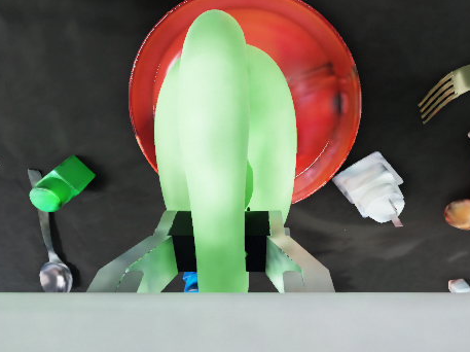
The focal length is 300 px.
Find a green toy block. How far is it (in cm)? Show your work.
Pixel: (69, 185)
Endpoints: (50, 172), (71, 198)
Size in the image = √((71 − 50)² + (198 − 172)²) = 33 px
Physical size ≈ 3.0 cm
Distance from the camera = focal length × physical size / size in the image = 300 × 3.0 / 33 = 27.3 cm
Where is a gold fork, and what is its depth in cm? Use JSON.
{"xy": [464, 73], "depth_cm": 25.2}
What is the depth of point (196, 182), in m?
0.08
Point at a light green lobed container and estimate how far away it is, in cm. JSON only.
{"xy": [206, 170], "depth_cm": 8.0}
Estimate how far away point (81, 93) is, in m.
0.27
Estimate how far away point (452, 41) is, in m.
0.24
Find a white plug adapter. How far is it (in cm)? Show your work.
Pixel: (369, 183)
Endpoints: (353, 164), (397, 215)
Size in the image = √((397 − 353)² + (215 − 164)²) = 67 px
Physical size ≈ 6.3 cm
Distance from the camera = focal length × physical size / size in the image = 300 × 6.3 / 67 = 28.2 cm
